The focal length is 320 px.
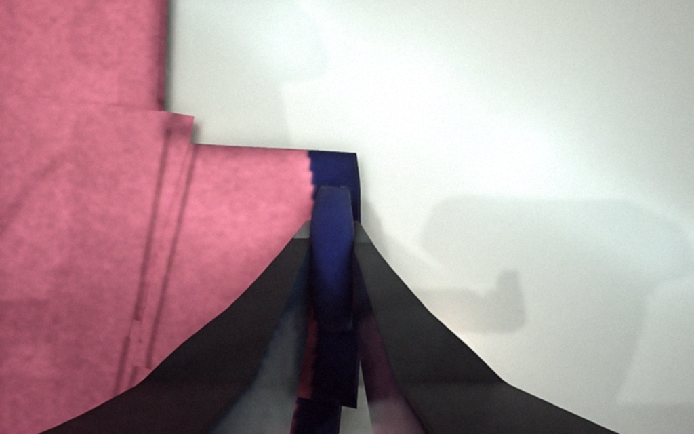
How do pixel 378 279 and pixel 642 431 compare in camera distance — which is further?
pixel 642 431

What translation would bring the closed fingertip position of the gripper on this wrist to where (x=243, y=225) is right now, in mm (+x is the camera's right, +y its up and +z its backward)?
(-29, 4, -2)

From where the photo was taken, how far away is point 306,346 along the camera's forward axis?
0.334ft

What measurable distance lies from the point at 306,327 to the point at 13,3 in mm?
142

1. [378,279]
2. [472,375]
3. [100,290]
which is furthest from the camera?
[100,290]

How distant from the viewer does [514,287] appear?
0.111m

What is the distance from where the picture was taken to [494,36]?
0.113 m

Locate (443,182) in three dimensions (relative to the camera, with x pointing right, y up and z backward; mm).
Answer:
(33, 12, -112)

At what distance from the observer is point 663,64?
11.3 cm

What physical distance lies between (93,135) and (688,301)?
0.209 metres

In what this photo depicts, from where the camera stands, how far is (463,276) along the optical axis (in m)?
0.111

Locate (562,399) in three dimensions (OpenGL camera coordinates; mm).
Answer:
(74, -62, -111)

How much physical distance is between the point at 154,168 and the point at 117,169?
0.012 meters

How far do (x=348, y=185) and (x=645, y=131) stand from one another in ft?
0.347

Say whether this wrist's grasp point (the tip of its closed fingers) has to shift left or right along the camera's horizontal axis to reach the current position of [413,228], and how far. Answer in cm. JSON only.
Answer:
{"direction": "right", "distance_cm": 2.7}

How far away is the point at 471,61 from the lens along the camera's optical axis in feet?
0.369

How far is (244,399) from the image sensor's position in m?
0.048

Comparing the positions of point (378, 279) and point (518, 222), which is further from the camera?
point (518, 222)

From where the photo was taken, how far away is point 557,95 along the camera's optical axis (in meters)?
0.112

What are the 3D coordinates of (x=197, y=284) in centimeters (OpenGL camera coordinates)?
(-4.8, -2.2, -10.4)

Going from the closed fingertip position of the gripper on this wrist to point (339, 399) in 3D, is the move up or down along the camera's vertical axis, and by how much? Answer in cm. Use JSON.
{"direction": "down", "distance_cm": 5.1}

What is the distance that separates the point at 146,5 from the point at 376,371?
0.131 metres

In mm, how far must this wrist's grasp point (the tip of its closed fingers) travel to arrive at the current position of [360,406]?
59

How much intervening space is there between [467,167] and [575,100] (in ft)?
0.146

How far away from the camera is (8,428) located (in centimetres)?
10.4

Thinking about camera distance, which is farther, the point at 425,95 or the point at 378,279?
the point at 425,95

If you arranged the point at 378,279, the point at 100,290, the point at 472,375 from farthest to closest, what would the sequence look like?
the point at 100,290 → the point at 378,279 → the point at 472,375
